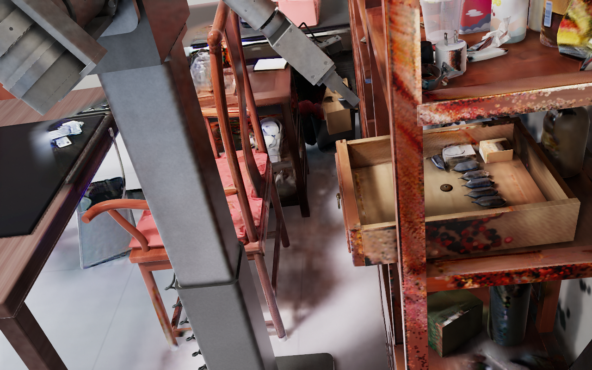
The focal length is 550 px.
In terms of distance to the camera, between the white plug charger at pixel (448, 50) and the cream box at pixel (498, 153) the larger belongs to the cream box.
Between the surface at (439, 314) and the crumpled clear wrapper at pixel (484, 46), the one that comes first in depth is the crumpled clear wrapper at pixel (484, 46).
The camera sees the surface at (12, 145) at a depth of 1.98 meters.
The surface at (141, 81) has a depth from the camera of 1.02 meters.
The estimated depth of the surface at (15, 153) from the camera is 1.92 meters.
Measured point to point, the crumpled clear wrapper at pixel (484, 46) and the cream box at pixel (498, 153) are 0.29 meters apart.
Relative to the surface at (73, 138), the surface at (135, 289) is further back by 0.47 meters.
